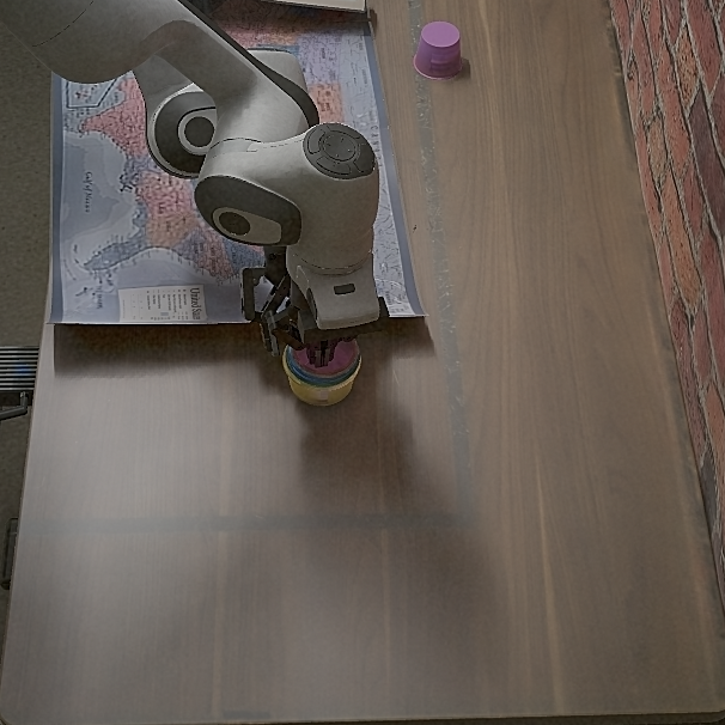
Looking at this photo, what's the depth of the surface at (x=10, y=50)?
3.38 meters
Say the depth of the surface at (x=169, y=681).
1.56 meters
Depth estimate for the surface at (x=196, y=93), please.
1.67 meters
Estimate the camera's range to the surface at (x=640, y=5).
2.00 meters
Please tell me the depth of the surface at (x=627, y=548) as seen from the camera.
1.67 meters
